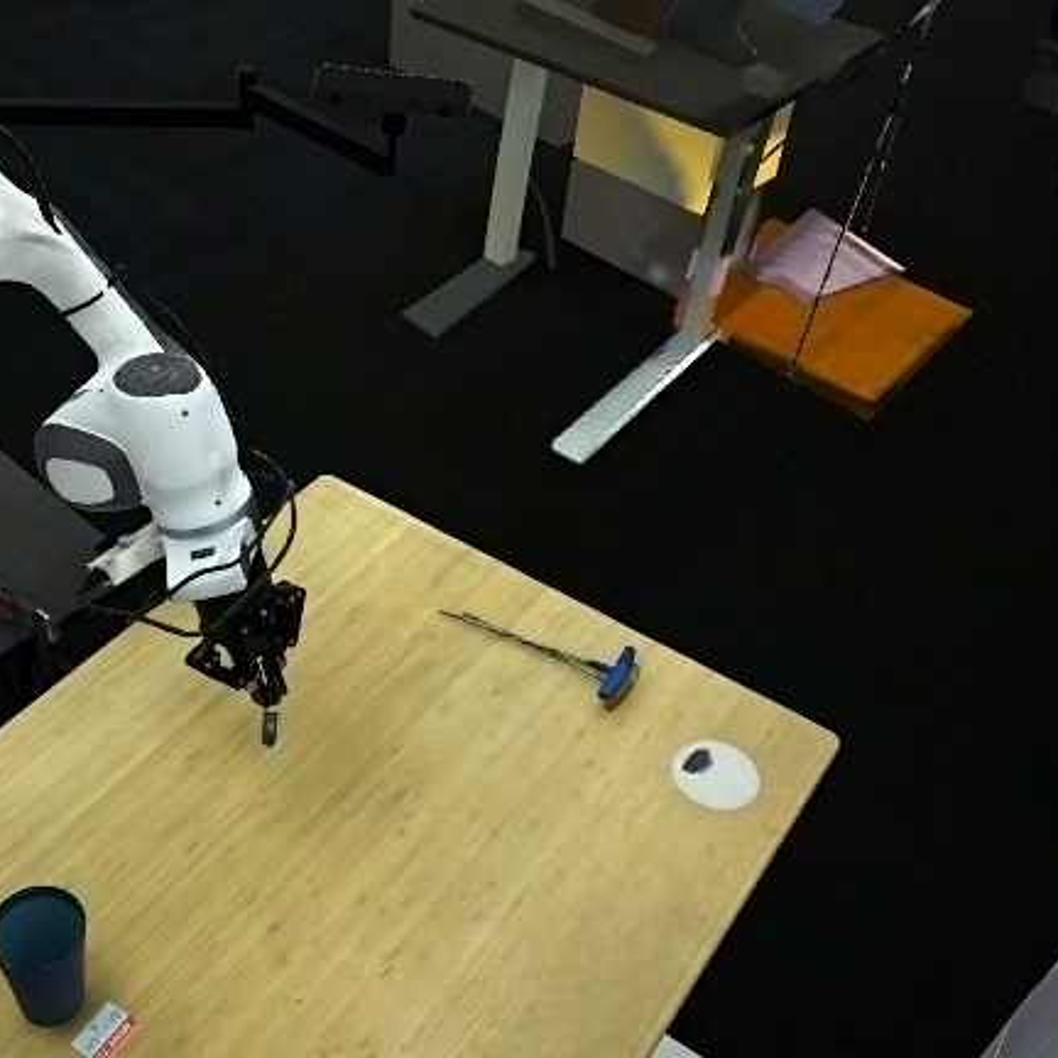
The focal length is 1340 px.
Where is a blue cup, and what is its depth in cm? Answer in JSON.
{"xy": [47, 917], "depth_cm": 122.8}
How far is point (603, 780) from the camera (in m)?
1.477
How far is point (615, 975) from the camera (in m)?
1.299
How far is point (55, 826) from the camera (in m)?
1.398
